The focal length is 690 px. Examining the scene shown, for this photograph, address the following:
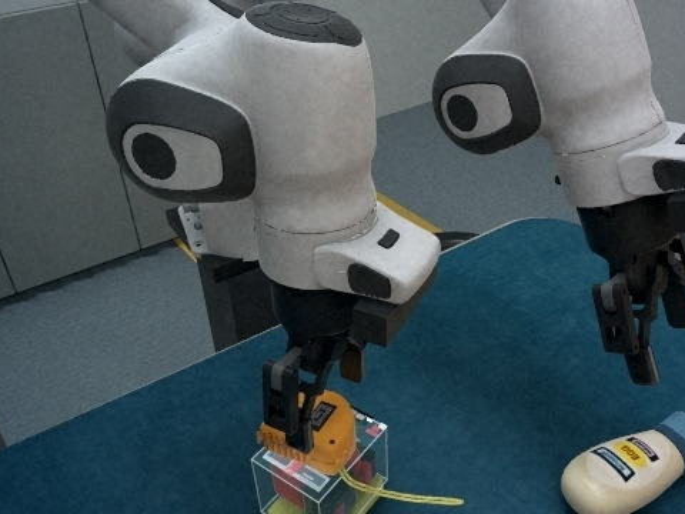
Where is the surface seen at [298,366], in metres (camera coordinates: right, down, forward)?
(-0.034, 0.086, 0.544)

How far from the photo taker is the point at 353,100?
41.9cm

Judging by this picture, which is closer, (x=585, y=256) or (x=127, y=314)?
(x=585, y=256)

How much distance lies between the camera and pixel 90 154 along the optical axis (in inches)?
82.28

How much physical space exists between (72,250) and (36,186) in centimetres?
24.6

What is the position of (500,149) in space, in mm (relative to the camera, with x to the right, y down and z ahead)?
(132, -90, 580)

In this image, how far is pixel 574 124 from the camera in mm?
521

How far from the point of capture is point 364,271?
45.9cm

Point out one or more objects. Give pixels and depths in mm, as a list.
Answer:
- cream mayonnaise bottle (615, 484): 646 mm
- tape measure cord (454, 500): 582 mm

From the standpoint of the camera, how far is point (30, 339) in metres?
2.050

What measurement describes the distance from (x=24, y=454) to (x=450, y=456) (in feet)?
1.529

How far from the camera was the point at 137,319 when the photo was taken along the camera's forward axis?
210.2 centimetres

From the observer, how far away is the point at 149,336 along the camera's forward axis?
6.675 feet

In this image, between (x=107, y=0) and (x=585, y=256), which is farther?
(x=585, y=256)

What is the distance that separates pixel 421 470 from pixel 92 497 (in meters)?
0.342

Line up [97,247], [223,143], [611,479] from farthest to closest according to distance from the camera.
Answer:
[97,247] > [611,479] > [223,143]

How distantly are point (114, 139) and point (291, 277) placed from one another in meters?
0.147

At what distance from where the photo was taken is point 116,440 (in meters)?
0.780
